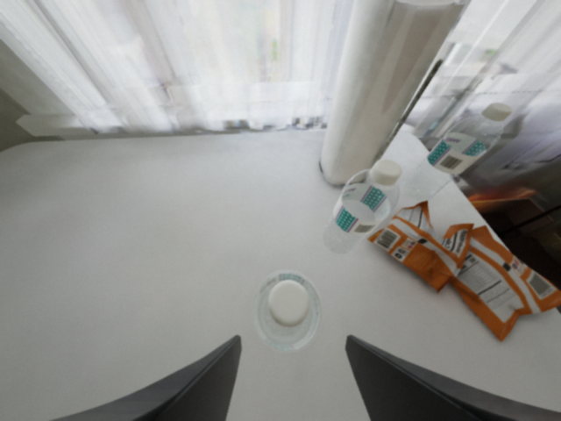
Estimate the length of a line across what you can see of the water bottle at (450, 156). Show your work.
Actual span ≈ 6.4 cm
Edges: (439, 142), (462, 170)
Span in pixels = √((462 − 439)² + (170 − 142)²) = 36 px
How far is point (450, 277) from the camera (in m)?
0.29
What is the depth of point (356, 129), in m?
0.30
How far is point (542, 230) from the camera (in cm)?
81.4
